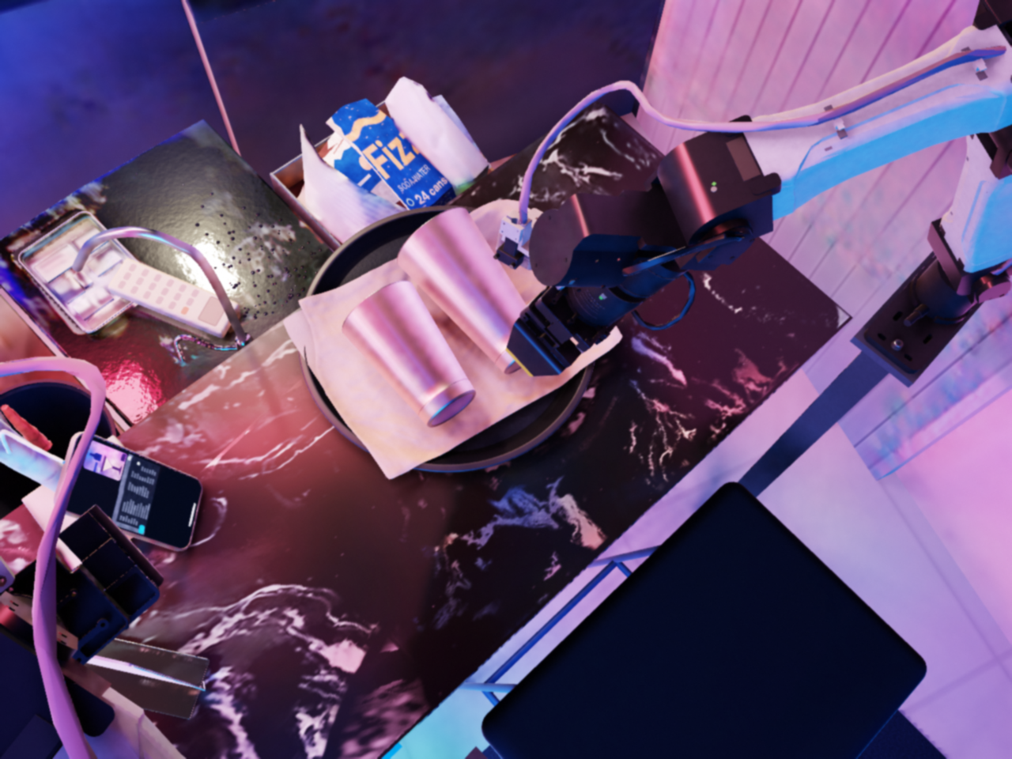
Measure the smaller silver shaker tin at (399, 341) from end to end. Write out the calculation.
True span ≈ 15.0 cm
Endpoints: (369, 295), (451, 419)
Apparent span = √((451 - 369)² + (419 - 295)²) = 149 px
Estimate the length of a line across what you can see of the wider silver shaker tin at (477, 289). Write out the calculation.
True span ≈ 7.6 cm
Endpoints: (449, 317), (502, 266)
Apparent span = √((502 - 449)² + (317 - 266)²) = 74 px
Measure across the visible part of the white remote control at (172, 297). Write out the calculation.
True span ≈ 4.6 cm
Endpoints: (165, 315), (180, 279)
Apparent span = √((180 - 165)² + (315 - 279)²) = 39 px
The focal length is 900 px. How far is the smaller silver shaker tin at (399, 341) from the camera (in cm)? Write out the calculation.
Depth = focal length × true span / apparent span = 900 × 15.0 / 149 = 90.6 cm
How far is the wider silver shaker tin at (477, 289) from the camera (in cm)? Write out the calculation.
Depth = focal length × true span / apparent span = 900 × 7.6 / 74 = 92.4 cm
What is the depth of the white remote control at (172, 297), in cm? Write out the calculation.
Depth = focal length × true span / apparent span = 900 × 4.6 / 39 = 106.2 cm
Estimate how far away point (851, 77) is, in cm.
163.0
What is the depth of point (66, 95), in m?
1.763
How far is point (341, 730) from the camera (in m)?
0.813
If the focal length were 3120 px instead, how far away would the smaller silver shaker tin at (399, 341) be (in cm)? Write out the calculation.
Depth = focal length × true span / apparent span = 3120 × 15.0 / 149 = 314.1 cm
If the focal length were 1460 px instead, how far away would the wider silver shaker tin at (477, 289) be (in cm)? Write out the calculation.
Depth = focal length × true span / apparent span = 1460 × 7.6 / 74 = 149.9 cm
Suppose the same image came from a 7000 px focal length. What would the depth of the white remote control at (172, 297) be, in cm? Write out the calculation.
Depth = focal length × true span / apparent span = 7000 × 4.6 / 39 = 825.6 cm
